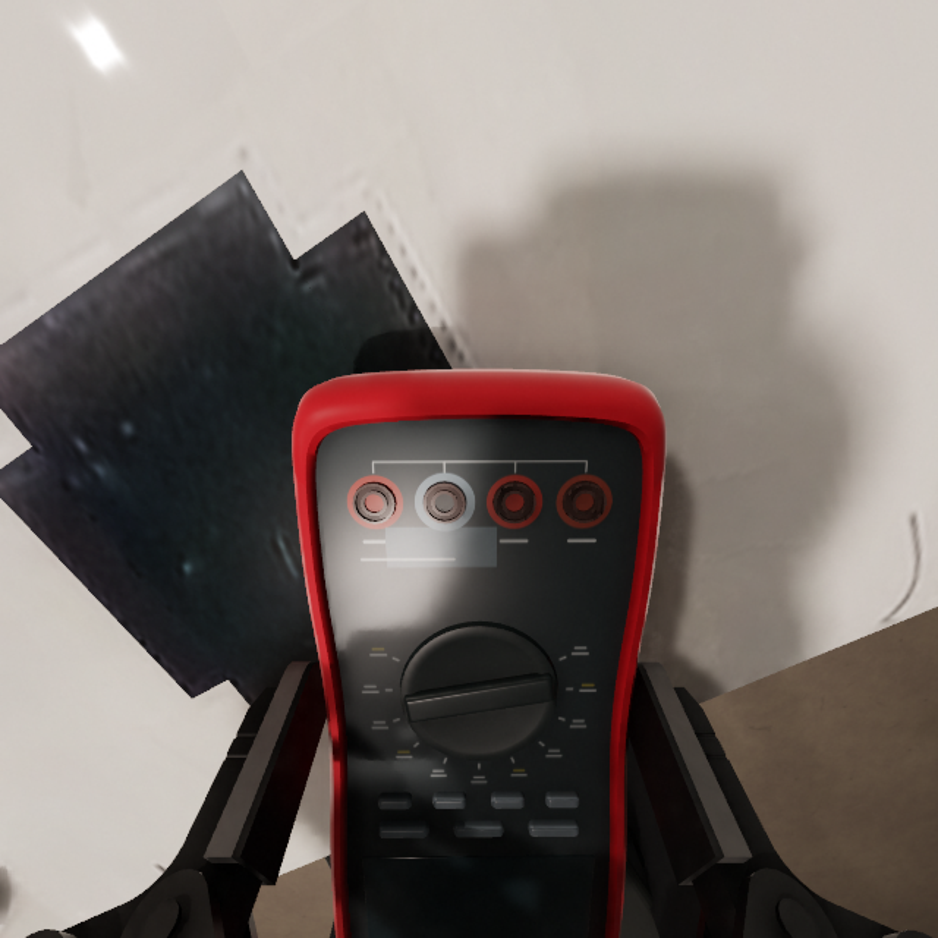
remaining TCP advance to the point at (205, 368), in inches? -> 1.9
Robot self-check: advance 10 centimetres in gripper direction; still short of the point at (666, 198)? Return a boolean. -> false
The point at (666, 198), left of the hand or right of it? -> right
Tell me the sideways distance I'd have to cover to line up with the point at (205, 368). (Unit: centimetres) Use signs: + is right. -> -8.3
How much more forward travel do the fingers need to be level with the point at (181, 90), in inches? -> 2.8
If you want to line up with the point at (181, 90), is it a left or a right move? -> left
